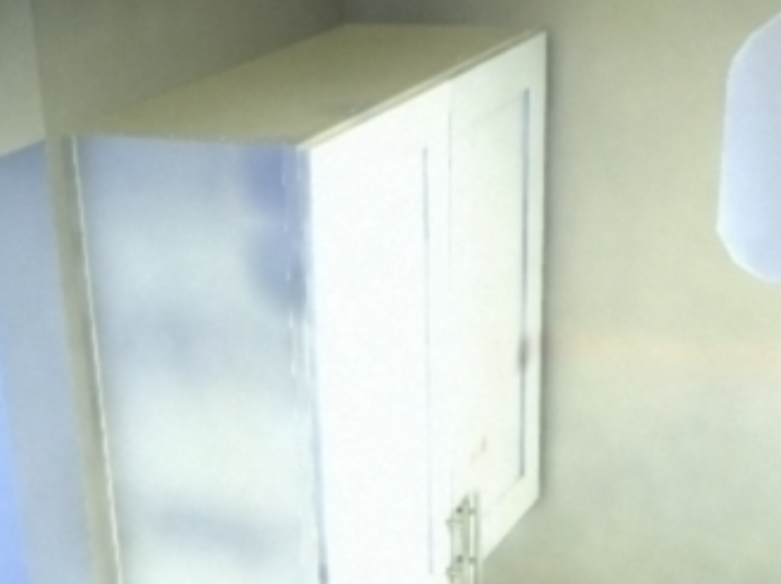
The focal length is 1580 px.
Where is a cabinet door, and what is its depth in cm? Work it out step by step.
Position in the image: (480, 371)
Edge pixels: (492, 52), (492, 550)
Apparent span = 550 − 52 = 498 px
True span ≈ 76.0 cm
Distance = focal length × true span ÷ apparent span = 1580 × 76.0 ÷ 498 = 241.1 cm
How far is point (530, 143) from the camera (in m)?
2.343
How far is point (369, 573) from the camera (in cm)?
209.2
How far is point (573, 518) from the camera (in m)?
2.644
